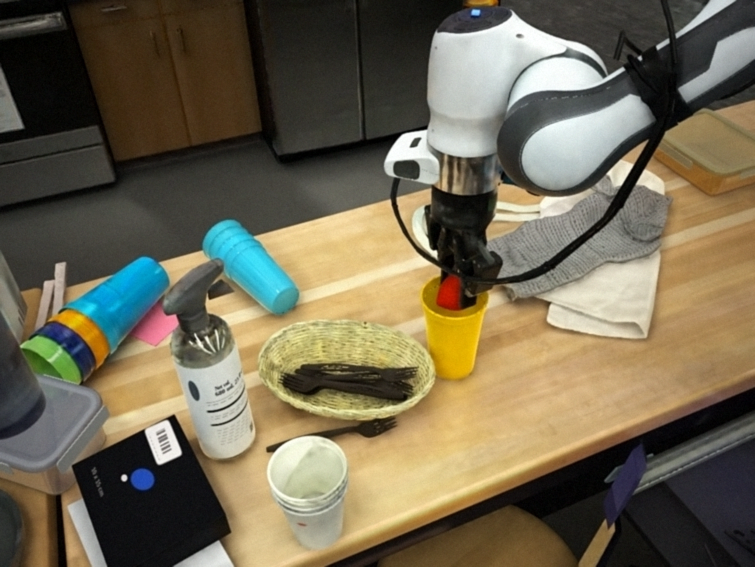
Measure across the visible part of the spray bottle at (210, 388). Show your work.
Real size ≈ 6.8 cm
Endpoints: (185, 397), (243, 378)
Size in the image = √((243 − 185)² + (397 − 378)²) = 61 px
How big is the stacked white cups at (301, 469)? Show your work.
Real size ≈ 8.1 cm
Endpoints: (267, 469), (347, 469)
Size in the image = 347 − 267 = 80 px
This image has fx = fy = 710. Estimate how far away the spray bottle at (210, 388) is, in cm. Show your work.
Distance = focal length × real size ÷ size in the image = 710 × 6.8 ÷ 61 = 79.1 cm
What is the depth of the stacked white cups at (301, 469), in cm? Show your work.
Distance = focal length × real size ÷ size in the image = 710 × 8.1 ÷ 80 = 71.9 cm
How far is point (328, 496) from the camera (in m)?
0.70
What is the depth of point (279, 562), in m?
0.77
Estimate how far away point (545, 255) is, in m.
1.11
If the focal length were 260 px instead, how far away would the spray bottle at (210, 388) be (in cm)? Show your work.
Distance = focal length × real size ÷ size in the image = 260 × 6.8 ÷ 61 = 29.0 cm
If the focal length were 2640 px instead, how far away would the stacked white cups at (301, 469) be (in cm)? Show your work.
Distance = focal length × real size ÷ size in the image = 2640 × 8.1 ÷ 80 = 267.3 cm
